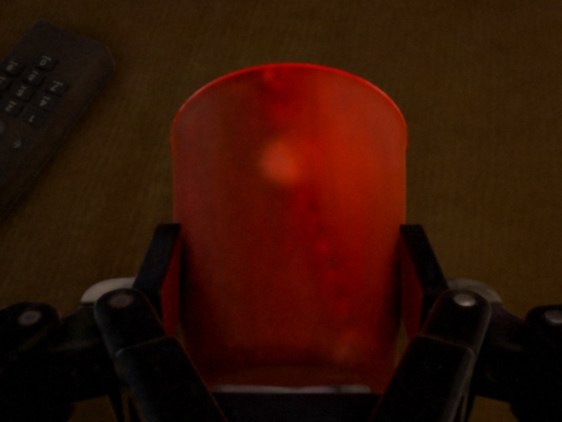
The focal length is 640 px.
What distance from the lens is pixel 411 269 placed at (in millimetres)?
164

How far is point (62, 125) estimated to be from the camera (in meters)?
0.281

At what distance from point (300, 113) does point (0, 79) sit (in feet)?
0.568

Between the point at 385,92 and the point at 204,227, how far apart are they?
0.514 feet

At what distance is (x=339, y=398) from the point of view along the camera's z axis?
117 millimetres

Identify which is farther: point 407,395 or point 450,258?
point 450,258

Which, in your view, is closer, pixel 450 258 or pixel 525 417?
pixel 525 417

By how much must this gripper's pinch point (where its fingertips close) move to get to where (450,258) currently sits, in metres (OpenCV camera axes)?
(0.066, 0.009, 0.067)

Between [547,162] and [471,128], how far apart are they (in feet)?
0.118

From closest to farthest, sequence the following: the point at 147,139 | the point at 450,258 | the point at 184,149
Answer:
the point at 184,149 < the point at 450,258 < the point at 147,139

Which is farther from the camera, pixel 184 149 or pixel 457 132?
pixel 457 132

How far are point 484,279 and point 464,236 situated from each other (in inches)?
0.76

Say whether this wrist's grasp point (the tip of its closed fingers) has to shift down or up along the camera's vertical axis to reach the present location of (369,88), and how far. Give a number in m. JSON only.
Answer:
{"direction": "up", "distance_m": 0.046}

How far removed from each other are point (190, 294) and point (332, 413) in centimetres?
6.4

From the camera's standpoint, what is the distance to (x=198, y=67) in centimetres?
30.4

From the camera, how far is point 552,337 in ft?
0.428

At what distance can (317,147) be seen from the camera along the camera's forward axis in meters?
0.171

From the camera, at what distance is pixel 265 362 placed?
0.493 feet

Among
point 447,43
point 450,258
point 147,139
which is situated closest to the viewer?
point 450,258

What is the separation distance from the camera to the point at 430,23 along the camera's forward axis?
0.324 meters

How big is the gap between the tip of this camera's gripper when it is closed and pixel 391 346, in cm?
4.6

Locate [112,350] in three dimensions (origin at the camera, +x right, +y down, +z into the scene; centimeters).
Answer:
(-3.3, 2.8, 12.7)

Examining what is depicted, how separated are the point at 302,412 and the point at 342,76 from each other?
0.104 m

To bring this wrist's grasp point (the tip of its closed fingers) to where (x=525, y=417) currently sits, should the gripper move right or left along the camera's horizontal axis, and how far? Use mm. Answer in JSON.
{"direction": "right", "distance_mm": 51}

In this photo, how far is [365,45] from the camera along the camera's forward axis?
312mm

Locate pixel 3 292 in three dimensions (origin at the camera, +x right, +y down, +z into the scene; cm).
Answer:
(-11.1, 3.2, 25.5)

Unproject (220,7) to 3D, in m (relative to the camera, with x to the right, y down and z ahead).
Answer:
(-0.030, -0.103, 0.324)
